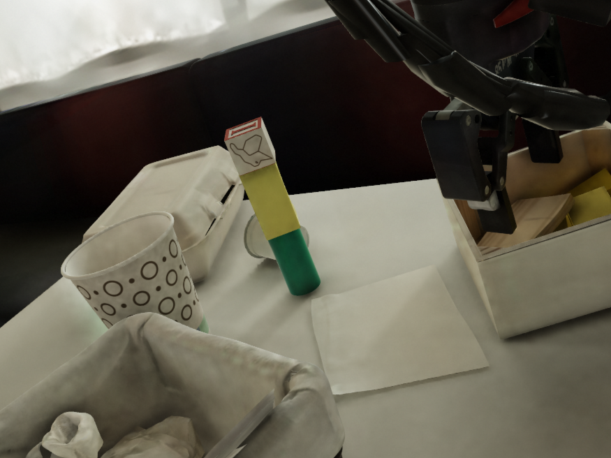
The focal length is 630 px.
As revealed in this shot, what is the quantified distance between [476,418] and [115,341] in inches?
8.69

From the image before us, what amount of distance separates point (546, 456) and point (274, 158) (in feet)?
0.885

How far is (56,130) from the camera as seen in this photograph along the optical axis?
5.819ft

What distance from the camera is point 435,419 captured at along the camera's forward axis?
0.367 m

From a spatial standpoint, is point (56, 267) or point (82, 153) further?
point (82, 153)

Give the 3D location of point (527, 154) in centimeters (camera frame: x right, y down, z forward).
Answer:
(16.9, -5.7, 48.5)

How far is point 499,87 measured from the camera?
6.49 inches

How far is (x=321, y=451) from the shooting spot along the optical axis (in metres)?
0.290

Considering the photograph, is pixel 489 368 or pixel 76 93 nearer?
pixel 489 368

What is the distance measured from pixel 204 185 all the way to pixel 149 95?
3.058 ft

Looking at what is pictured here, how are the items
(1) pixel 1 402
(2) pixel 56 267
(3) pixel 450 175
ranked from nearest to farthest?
(3) pixel 450 175 → (1) pixel 1 402 → (2) pixel 56 267

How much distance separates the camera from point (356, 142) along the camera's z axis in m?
1.266

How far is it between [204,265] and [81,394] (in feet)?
0.796

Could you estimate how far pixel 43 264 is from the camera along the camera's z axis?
1.628 m

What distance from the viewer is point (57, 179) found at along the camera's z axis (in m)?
1.870

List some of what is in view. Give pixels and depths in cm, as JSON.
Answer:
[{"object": "green block", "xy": [289, 246], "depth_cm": 51.6}, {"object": "napkin", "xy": [429, 341], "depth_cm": 42.6}, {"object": "yellow block", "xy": [278, 209], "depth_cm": 49.9}, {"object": "crumpled paper", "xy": [74, 442], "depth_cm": 34.1}, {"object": "beige tissue", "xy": [174, 426], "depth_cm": 38.9}]

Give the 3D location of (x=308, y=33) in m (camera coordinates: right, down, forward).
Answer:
(0.007, -0.382, 1.228)

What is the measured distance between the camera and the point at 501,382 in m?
0.375
